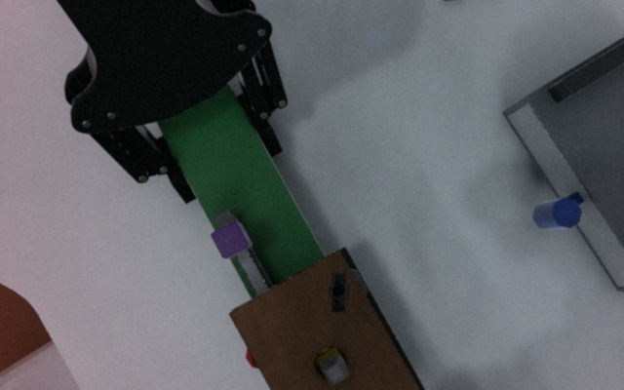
Need depth of the spot at x=343, y=101 from the camera. Measure in cm. Number only.
30
Let me know whether the spot at x=131, y=134 is farther from the camera than 10 cm.
Yes
Calculate the distance from the spot at x=366, y=259 to the spot at x=184, y=192. Measure in cm. Number only.
10
